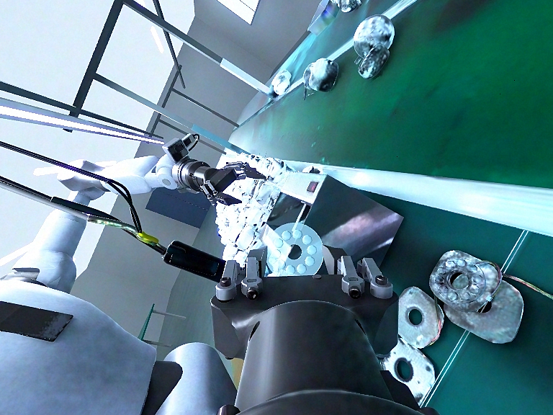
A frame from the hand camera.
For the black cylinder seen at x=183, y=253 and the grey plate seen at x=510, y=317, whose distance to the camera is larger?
the black cylinder
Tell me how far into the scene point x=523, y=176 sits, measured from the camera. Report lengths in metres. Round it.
0.24 metres
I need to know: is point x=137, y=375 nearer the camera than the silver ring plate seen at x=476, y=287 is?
no
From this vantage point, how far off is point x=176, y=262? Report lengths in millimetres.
345 millimetres
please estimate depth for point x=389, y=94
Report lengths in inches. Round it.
20 inches
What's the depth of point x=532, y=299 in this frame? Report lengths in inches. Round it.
8 inches
